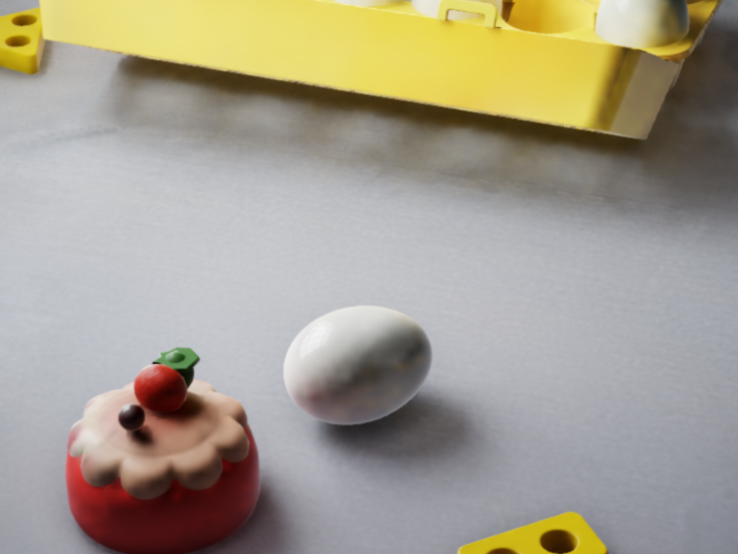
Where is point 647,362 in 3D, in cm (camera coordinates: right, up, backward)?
(10.2, -3.1, -82.5)

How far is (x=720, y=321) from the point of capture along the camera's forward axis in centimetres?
84.7

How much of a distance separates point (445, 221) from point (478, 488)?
17.6cm

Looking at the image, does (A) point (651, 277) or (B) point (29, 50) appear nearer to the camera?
(A) point (651, 277)

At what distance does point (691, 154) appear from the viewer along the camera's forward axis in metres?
0.956

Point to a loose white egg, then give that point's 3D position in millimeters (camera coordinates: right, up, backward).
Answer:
(360, 344), at (-3, -23, -774)

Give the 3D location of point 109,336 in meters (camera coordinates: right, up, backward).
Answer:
(-0.098, -0.022, -0.849)

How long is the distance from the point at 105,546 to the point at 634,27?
36.4cm

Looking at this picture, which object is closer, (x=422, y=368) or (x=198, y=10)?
(x=422, y=368)

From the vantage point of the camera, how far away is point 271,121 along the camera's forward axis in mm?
990

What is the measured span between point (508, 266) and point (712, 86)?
17.8cm

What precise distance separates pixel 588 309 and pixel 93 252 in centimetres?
19.9

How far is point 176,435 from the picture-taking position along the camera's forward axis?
2.410 feet

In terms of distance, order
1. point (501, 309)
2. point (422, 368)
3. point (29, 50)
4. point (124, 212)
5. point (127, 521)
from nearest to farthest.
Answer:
point (127, 521)
point (422, 368)
point (501, 309)
point (124, 212)
point (29, 50)

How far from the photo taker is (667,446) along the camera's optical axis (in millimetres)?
782

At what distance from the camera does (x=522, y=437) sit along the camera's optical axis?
0.788 metres

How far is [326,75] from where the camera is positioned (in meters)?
0.926

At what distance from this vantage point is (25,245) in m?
0.906
